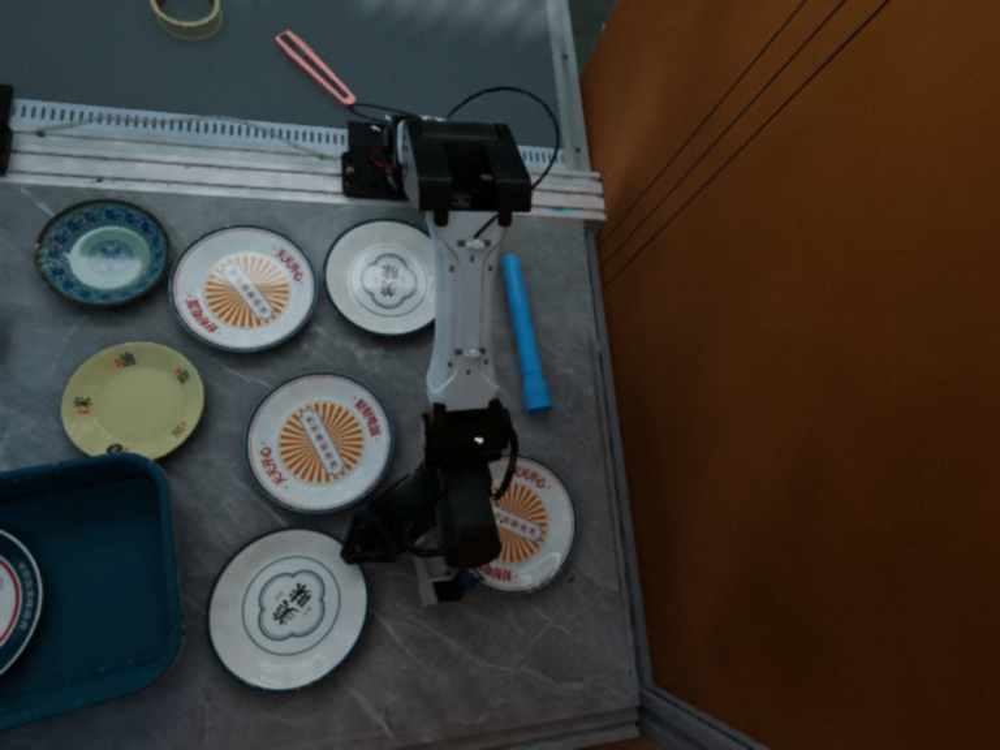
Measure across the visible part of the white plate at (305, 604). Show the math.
Physical span ≈ 17.9 cm
Edge pixels: (231, 554), (342, 665)
Span in the image = √((342 − 231)² + (665 − 554)²) = 157 px
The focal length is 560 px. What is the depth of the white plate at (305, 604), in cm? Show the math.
Depth = focal length × physical span / span in the image = 560 × 17.9 / 157 = 63.8 cm
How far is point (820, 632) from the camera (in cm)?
48.7
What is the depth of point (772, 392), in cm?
54.4
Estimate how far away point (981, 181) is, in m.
0.360
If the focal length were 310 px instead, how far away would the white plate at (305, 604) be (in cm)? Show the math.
Depth = focal length × physical span / span in the image = 310 × 17.9 / 157 = 35.3 cm
